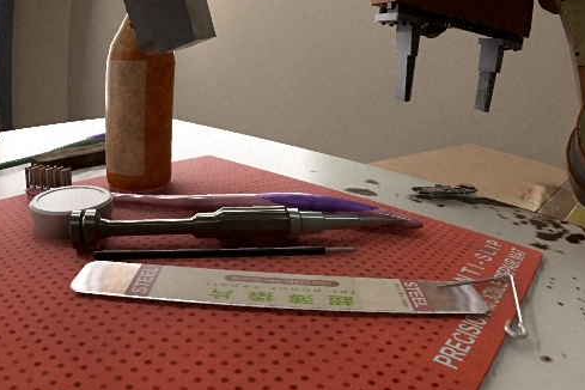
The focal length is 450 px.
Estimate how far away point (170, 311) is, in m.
0.110
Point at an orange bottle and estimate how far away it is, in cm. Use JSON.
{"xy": [135, 83], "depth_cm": 17.2}
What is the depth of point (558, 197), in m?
0.635
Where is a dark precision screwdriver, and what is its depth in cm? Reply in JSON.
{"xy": [202, 225], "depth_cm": 14.4}
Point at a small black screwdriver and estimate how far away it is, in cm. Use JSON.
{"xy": [284, 250], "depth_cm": 14.8}
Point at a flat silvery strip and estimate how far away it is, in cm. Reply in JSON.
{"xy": [223, 288], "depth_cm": 12.1}
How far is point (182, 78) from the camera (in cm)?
162.6
